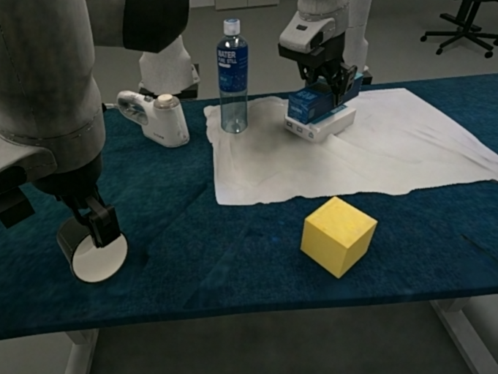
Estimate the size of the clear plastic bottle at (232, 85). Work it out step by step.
Actual size: about 20.8 cm
Opposite edges: (232, 35), (232, 133)
Size in pixels = 133 - 35 = 98 px
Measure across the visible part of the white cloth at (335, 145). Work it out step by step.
Actual size: about 56.1 cm
Opposite edges: (213, 153), (474, 136)
Size in pixels = sqrt((474 - 213)^2 + (153 - 136)^2) = 262 px
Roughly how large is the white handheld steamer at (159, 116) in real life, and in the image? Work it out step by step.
Actual size: about 19.4 cm
Opposite edges: (117, 95), (187, 130)
Size in pixels = sqrt((187 - 117)^2 + (130 - 95)^2) = 78 px
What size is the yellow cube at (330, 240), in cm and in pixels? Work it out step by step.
Actual size: about 9.6 cm
Opposite edges: (315, 260), (356, 208)
Size in pixels = sqrt((356 - 315)^2 + (260 - 208)^2) = 66 px
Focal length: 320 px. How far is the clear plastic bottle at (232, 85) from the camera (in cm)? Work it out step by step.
Distance = focal length * actual size / size in pixels = 320 * 20.8 / 98 = 67.9 cm
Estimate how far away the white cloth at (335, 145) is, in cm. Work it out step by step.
Distance = focal length * actual size / size in pixels = 320 * 56.1 / 262 = 68.5 cm
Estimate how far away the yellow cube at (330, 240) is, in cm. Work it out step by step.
Distance = focal length * actual size / size in pixels = 320 * 9.6 / 66 = 46.5 cm
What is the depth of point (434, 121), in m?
0.75
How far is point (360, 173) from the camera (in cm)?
62.7
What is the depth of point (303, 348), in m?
1.08
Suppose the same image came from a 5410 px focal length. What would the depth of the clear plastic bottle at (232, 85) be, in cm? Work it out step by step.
Distance = focal length * actual size / size in pixels = 5410 * 20.8 / 98 = 1148.2 cm
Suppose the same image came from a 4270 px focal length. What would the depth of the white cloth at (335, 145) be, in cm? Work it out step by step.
Distance = focal length * actual size / size in pixels = 4270 * 56.1 / 262 = 914.3 cm
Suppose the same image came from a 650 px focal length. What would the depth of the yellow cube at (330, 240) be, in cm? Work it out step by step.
Distance = focal length * actual size / size in pixels = 650 * 9.6 / 66 = 94.5 cm
